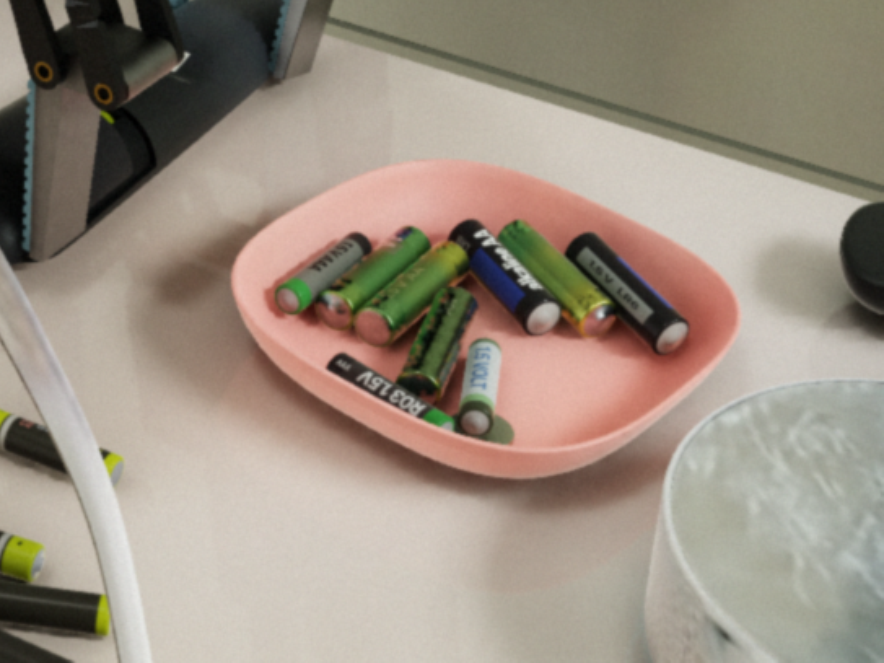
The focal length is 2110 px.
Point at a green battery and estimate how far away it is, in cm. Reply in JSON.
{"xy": [420, 375], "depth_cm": 60.9}
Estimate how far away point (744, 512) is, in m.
0.535
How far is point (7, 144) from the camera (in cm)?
66.0
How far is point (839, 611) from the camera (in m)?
0.507
